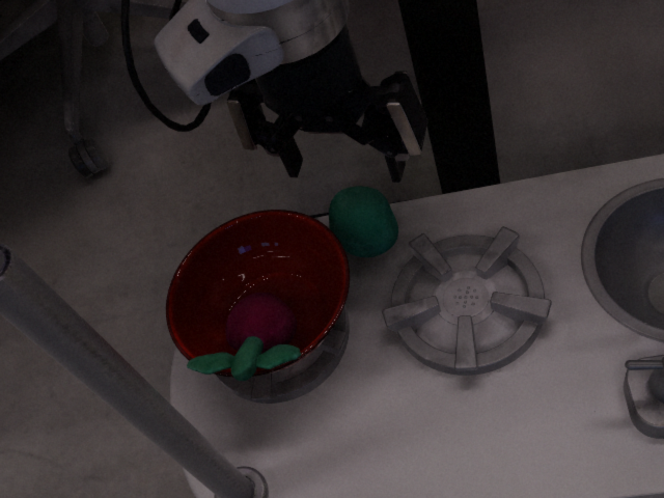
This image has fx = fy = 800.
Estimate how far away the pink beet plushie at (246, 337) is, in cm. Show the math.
Real size ≈ 9.4 cm
Edge pixels: (186, 363), (295, 317)
Apparent size = √((295 - 186)² + (363 - 317)²) = 118 px
Distance from the camera = focal length × real size / apparent size = 800 × 9.4 / 118 = 63.7 cm
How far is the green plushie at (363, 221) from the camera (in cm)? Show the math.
Real size ≈ 6.9 cm
Edge pixels: (342, 189), (384, 253)
Apparent size = √((384 - 342)² + (253 - 189)²) = 77 px
Distance from the camera = focal length × real size / apparent size = 800 × 6.9 / 77 = 71.7 cm
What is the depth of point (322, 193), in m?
1.371
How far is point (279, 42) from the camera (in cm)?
50.3
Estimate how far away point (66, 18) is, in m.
1.563
